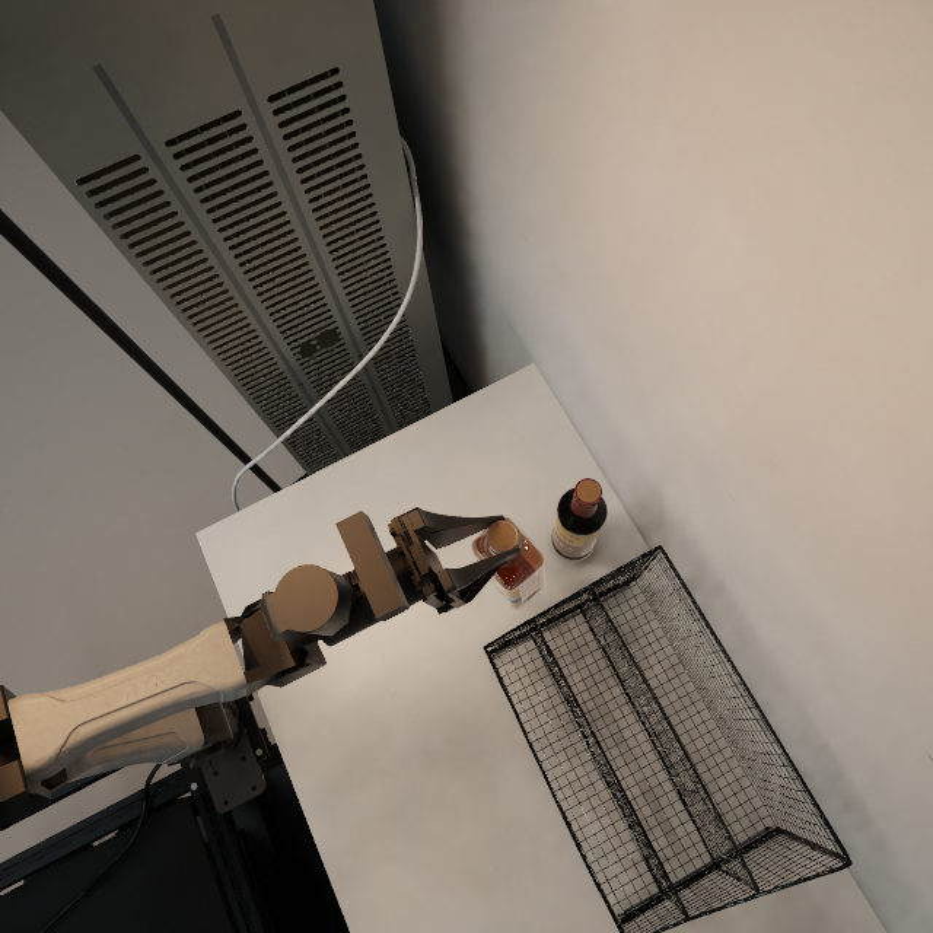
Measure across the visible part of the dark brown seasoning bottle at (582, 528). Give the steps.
Actual size ≈ 5.8 cm
Edges: (555, 520), (599, 533)
Size in pixels = √((599 - 555)² + (533 - 520)²) = 46 px
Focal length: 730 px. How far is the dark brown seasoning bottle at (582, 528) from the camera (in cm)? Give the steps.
Depth = focal length × actual size / size in pixels = 730 × 5.8 / 46 = 92.0 cm
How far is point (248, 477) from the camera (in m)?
1.95
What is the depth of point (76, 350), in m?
2.11
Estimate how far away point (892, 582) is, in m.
0.53
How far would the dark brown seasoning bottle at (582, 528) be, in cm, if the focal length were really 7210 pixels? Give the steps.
Depth = focal length × actual size / size in pixels = 7210 × 5.8 / 46 = 909.1 cm
